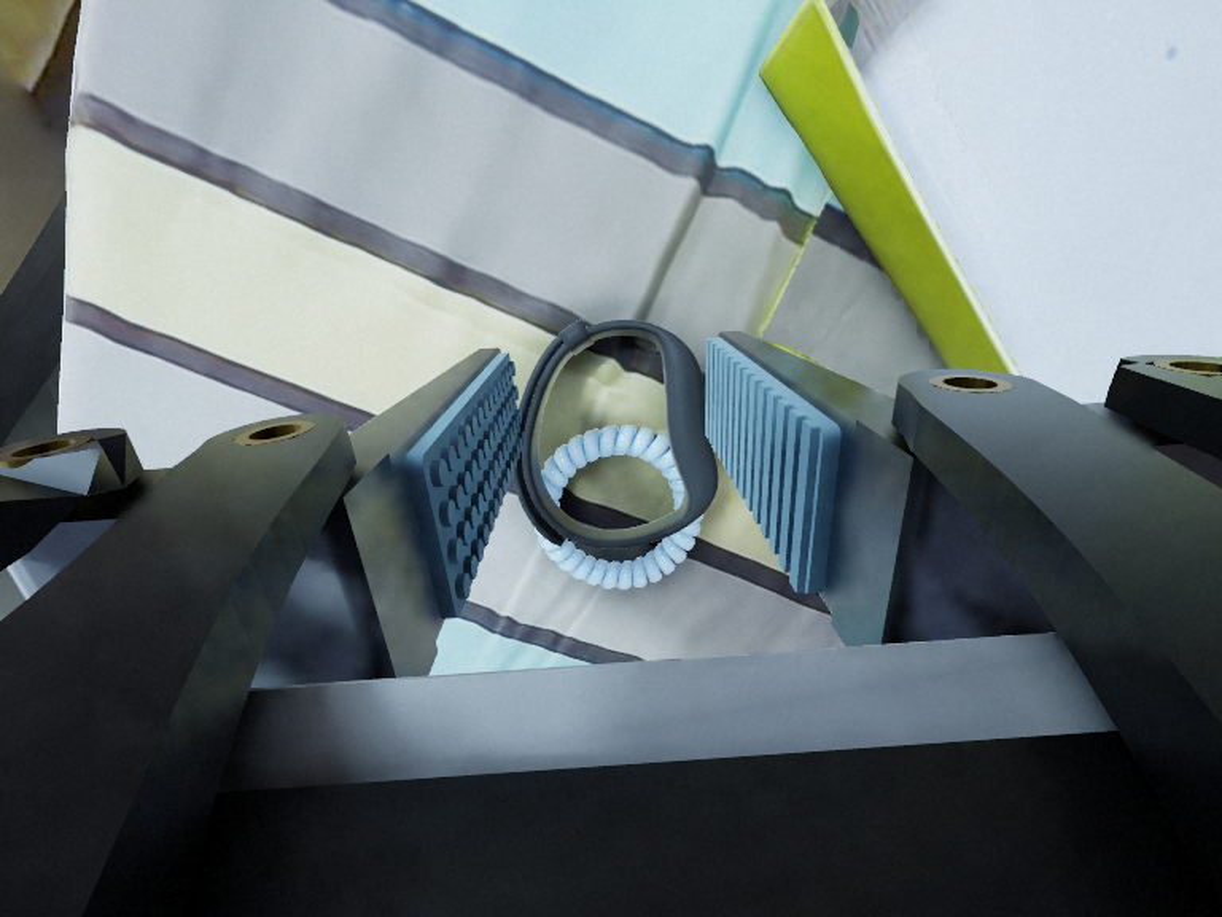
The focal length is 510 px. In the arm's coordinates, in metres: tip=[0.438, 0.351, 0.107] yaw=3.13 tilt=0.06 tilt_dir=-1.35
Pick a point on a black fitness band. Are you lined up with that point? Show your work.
Black fitness band: pixel (699, 489)
Spot straight below the gripper: (611, 364)
Offset right in the image ~ 0.021 m
Offset up in the image ~ -0.031 m
Image right, in the arm's axes = (cos(yaw), sin(yaw)) = (cos(3.13), sin(3.13)) = (-1.000, 0.012)
Image up, in the arm's axes = (-sin(yaw), cos(yaw)) = (-0.012, -1.000)
Move = offset right * image right + offset up * image up = 0.021 * (-1.000, 0.012) + (-0.031) * (-0.012, -1.000) = (-0.021, 0.031) m
New position = tip + move = (0.438, 0.351) + (-0.021, 0.031) = (0.417, 0.382) m
Distance to move = sqrt((-0.021)**2 + 0.031**2) = 0.037 m
Lined up (within 0.02 m)? 0.037 >= 0.02, so no
